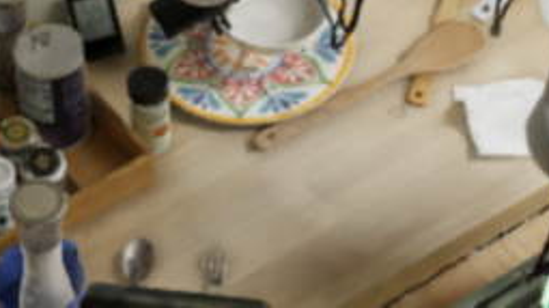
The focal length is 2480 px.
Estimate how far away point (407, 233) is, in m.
2.885
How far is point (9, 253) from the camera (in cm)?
284.7
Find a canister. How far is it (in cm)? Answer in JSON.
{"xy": [48, 48], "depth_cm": 291.8}
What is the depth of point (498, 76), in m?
3.036
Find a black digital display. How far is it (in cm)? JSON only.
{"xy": [102, 11], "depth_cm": 308.1}
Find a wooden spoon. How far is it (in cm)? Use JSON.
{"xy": [444, 37], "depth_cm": 306.6}
